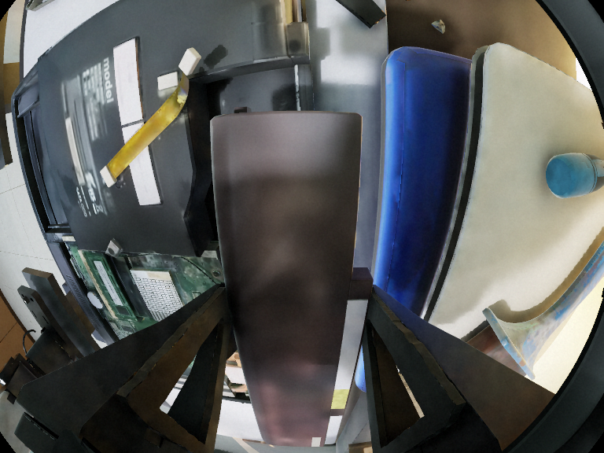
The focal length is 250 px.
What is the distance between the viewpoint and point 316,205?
0.07 m

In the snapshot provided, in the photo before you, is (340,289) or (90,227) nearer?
(340,289)

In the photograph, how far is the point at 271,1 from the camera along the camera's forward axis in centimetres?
6.7

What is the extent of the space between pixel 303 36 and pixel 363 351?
0.12 m

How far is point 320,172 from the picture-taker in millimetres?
68

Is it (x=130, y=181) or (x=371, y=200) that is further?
(x=371, y=200)

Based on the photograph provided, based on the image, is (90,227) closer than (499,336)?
No

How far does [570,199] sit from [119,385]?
17.5 cm

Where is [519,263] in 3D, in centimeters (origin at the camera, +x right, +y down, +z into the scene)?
(10.5, 1.8, 8.9)

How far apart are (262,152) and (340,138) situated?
0.02 metres

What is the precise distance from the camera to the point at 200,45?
75 millimetres

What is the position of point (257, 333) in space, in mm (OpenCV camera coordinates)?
(-17, 40, 88)

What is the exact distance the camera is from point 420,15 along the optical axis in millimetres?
91

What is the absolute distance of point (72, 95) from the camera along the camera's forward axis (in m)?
0.08

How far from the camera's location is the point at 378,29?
9.5 centimetres

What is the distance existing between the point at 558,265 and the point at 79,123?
0.28 metres

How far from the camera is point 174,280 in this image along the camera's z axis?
152mm
